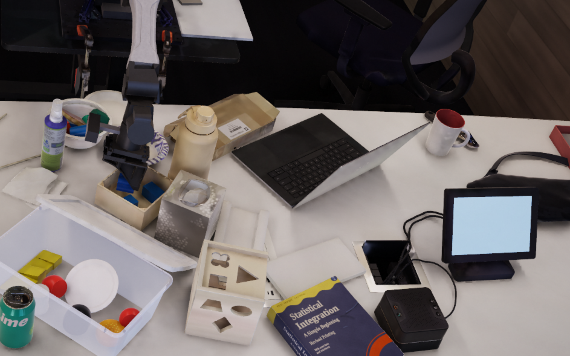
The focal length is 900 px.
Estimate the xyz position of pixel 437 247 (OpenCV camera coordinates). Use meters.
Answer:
(0.379, 0.172, 2.218)

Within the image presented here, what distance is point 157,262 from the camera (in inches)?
70.07

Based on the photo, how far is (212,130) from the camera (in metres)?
2.00

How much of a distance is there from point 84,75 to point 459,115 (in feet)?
3.33

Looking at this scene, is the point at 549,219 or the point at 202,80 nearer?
the point at 549,219

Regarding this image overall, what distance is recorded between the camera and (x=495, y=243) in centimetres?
214.4

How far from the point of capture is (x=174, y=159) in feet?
6.73

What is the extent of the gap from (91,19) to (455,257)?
1097mm

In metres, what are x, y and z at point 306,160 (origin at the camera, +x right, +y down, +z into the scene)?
(0.055, -0.045, 2.323)

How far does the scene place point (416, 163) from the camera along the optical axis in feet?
8.04

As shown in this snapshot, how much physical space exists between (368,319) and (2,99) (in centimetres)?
201.0

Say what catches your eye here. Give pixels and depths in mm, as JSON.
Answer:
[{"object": "black tablet", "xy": [481, 253], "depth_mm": 2132}, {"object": "blue book", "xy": [321, 318], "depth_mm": 1896}, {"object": "chair", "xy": [332, 26], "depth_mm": 3330}, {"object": "laptop", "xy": [305, 162], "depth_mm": 2317}, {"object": "white tub lid", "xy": [127, 233], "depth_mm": 1933}, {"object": "grey tissue box", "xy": [182, 229], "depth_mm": 1960}]

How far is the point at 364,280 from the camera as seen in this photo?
81.59 inches

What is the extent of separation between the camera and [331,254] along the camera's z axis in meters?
2.09

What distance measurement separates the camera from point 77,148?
85.33 inches

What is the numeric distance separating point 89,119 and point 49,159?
0.17 metres

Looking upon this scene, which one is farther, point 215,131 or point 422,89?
point 422,89

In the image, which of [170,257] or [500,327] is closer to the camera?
[170,257]
